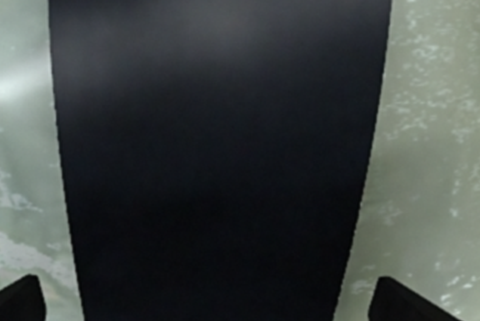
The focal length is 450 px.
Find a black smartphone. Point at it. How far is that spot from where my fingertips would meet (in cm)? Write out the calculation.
Where the fingertips would meet: at (205, 300), depth ≈ 11.2 cm
Black smartphone: at (175, 198), depth ≈ 10.8 cm
Forward = object depth − fingertip depth = 10.8 − 11.2 = -0.4 cm
Right of the fingertips ≈ -0.7 cm
Down from the fingertips ≈ -2.7 cm
Distance = √(forward² + right² + down²) = √((-0.4)² + (-0.7)² + (-2.7)²) = 2.8 cm
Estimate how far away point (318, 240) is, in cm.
11.2
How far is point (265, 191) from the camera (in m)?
0.11
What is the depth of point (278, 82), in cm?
9.6
